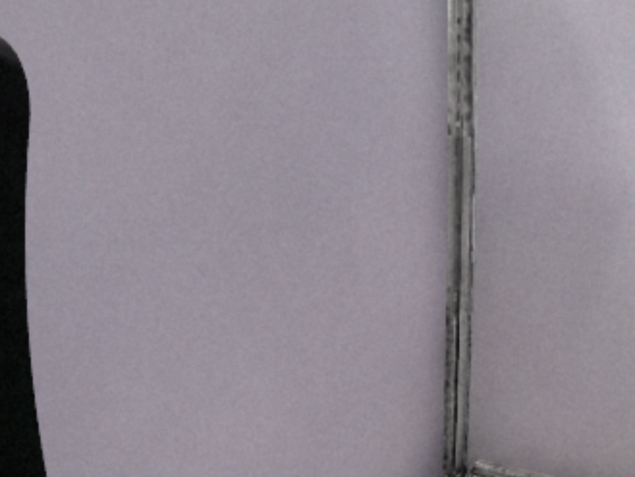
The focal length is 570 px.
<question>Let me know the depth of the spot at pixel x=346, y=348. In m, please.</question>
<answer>0.512</answer>
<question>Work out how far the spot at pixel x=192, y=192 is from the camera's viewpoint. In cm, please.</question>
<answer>34.0</answer>
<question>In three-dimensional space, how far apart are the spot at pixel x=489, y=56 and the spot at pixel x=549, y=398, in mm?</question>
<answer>443</answer>
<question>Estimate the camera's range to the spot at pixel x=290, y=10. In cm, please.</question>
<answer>38.9</answer>
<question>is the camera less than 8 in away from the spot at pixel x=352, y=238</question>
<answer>no</answer>
